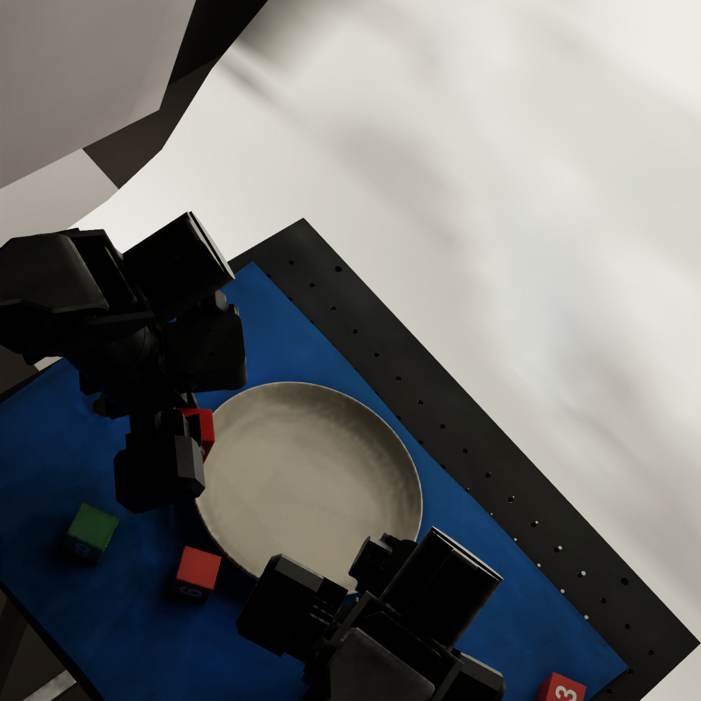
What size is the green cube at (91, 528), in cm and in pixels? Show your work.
Actual size ≈ 4.0 cm
Edge pixels: (79, 555), (101, 509)
Size in the image = √((101 - 79)² + (555 - 509)²) = 51 px
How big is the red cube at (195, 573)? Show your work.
Actual size ≈ 3.9 cm
Edge pixels: (188, 598), (203, 551)
Size in the image = √((203 - 188)² + (598 - 551)²) = 49 px
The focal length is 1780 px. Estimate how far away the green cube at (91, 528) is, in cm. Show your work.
Depth = focal length × actual size / size in the image = 1780 × 4.0 / 51 = 139.6 cm
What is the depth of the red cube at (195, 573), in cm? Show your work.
Depth = focal length × actual size / size in the image = 1780 × 3.9 / 49 = 141.7 cm
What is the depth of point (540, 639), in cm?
147.6
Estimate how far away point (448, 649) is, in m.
1.128
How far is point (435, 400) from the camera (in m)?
1.579
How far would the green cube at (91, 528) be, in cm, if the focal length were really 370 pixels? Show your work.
Depth = focal length × actual size / size in the image = 370 × 4.0 / 51 = 29.0 cm
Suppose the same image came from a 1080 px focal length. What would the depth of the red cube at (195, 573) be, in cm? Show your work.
Depth = focal length × actual size / size in the image = 1080 × 3.9 / 49 = 86.0 cm
